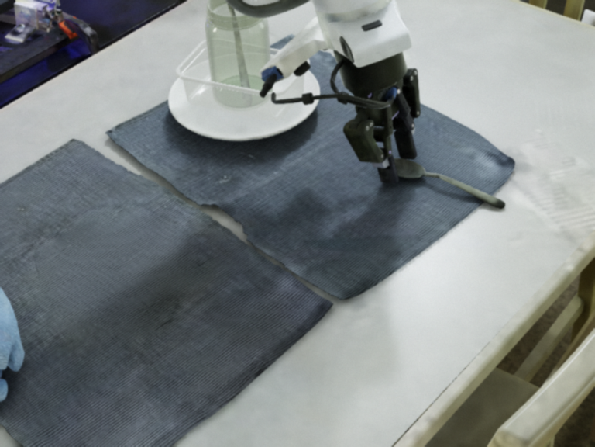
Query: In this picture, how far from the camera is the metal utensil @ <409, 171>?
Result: 1.28m
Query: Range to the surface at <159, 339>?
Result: 1.10m
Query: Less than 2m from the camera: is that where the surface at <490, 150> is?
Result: Yes
